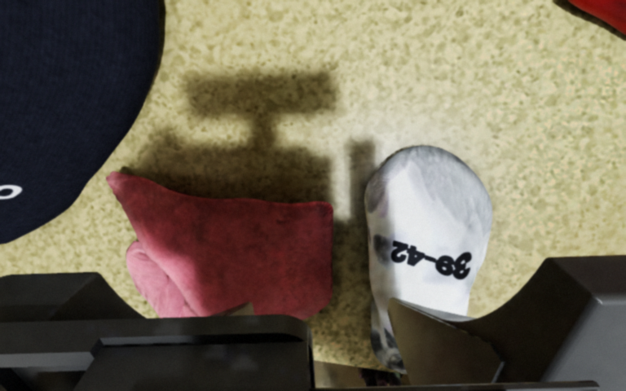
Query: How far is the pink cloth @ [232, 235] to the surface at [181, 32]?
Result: 14.4 centimetres
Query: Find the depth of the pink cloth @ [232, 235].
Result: 18.3 centimetres
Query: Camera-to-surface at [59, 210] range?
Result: 22.1 centimetres
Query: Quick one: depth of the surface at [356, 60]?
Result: 19.1 centimetres
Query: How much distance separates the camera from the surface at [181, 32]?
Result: 19.7 centimetres
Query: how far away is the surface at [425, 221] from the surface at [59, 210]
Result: 26.8 centimetres
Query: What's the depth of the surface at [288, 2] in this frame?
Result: 18.8 centimetres
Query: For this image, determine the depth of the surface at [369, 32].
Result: 18.8 centimetres
